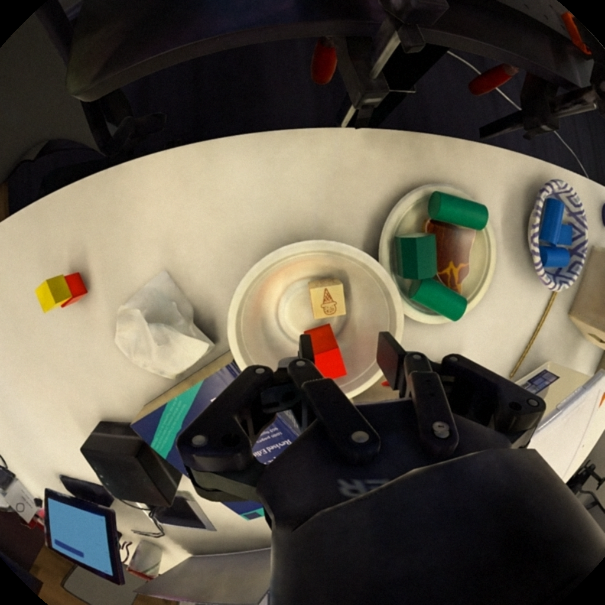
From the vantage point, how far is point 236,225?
0.846ft

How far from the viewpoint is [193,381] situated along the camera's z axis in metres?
0.273

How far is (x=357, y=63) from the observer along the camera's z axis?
130mm

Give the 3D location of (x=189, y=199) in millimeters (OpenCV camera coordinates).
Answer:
(-114, -104, 248)

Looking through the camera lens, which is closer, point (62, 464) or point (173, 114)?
point (62, 464)

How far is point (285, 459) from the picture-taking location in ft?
0.227

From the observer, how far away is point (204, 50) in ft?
0.328

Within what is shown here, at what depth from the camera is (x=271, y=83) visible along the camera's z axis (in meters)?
0.813

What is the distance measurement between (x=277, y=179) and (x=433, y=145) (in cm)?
17.5

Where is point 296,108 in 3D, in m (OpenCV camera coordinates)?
(-0.023, -0.735, 0.851)

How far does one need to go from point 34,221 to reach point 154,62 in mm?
320

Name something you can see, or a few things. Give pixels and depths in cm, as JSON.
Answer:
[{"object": "white crumpled napkin", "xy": [168, 342], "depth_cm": 22.9}, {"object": "green cylinder", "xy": [419, 289], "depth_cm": 25.0}, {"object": "tablet", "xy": [90, 521], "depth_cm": 30.4}, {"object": "wooden block", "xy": [332, 292], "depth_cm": 24.2}]

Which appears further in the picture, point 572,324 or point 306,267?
point 572,324

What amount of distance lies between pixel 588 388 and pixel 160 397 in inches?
22.56

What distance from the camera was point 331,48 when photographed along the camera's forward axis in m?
0.168

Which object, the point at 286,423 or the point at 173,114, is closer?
the point at 286,423

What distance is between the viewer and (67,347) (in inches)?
11.31

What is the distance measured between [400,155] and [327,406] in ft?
0.860
